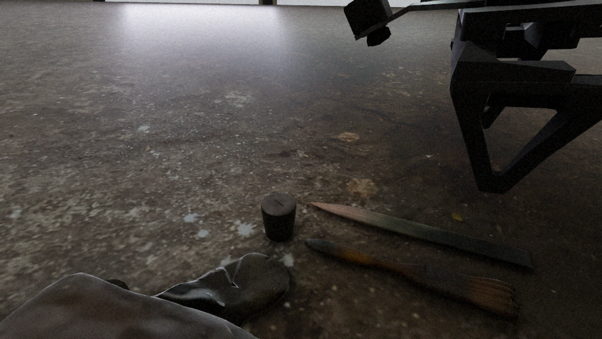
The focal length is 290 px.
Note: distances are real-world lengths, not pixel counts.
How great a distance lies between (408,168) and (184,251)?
305 mm

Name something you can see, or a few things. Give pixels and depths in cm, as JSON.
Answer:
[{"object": "small dark round plug", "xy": [281, 204], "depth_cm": 27.5}, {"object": "pointed flat strip", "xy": [354, 212], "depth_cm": 31.9}, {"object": "small brush", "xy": [500, 298], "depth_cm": 23.0}]

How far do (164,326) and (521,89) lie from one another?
201mm

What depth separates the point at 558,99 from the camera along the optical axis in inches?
5.15

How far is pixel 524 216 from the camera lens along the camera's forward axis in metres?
0.33

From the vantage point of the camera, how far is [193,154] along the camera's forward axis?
0.42 meters

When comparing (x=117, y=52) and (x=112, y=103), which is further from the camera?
(x=117, y=52)

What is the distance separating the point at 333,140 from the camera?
46.7cm

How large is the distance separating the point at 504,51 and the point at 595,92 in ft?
0.42

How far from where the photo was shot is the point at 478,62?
5.18 inches

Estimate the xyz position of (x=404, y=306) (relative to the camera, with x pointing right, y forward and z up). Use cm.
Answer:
(8.5, 23.6, -11.2)

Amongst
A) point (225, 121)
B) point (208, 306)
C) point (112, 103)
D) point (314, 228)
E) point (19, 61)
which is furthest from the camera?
point (19, 61)

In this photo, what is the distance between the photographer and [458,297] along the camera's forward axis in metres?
0.23

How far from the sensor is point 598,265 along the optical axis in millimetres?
274

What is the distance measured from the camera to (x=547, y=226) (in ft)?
1.03

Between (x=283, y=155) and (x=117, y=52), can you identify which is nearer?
(x=283, y=155)

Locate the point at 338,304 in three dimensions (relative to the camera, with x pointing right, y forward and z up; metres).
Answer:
(0.031, 0.236, -0.111)

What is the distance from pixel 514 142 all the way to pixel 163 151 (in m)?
0.56
